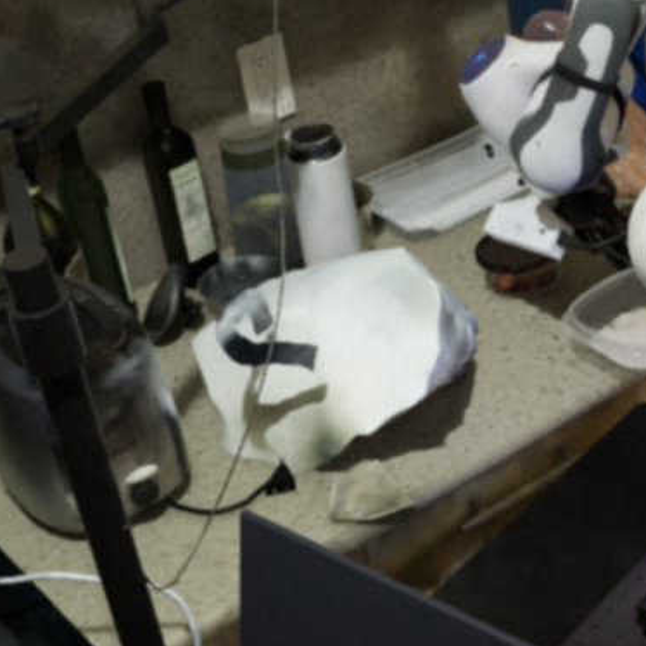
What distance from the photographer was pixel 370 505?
1694mm

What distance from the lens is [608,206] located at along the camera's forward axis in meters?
1.839

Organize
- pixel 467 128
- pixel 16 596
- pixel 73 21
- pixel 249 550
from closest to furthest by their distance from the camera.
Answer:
pixel 249 550 → pixel 16 596 → pixel 73 21 → pixel 467 128

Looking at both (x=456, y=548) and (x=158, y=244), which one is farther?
(x=158, y=244)

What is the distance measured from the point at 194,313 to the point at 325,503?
0.409 metres

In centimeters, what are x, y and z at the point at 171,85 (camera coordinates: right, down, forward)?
(-19.0, -29.9, 209.6)

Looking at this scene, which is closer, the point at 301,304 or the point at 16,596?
the point at 16,596

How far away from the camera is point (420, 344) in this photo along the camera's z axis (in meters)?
1.671

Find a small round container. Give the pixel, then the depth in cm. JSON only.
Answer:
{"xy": [532, 289], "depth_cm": 199.4}

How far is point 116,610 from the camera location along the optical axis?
1.285m

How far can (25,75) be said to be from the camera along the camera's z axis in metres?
1.979

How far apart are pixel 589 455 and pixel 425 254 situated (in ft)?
1.584

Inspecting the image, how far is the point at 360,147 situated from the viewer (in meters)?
2.298

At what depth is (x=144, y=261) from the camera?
2.166 m

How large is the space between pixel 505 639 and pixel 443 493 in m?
0.673

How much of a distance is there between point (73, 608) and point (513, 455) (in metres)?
0.489

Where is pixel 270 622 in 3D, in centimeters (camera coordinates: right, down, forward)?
(-3.9, 22.0, 121.9)

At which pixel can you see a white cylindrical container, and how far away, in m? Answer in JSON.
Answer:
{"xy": [311, 170], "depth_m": 1.959}

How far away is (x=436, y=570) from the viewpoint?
1818 mm

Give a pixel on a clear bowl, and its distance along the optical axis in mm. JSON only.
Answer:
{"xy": [603, 306], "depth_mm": 1908}
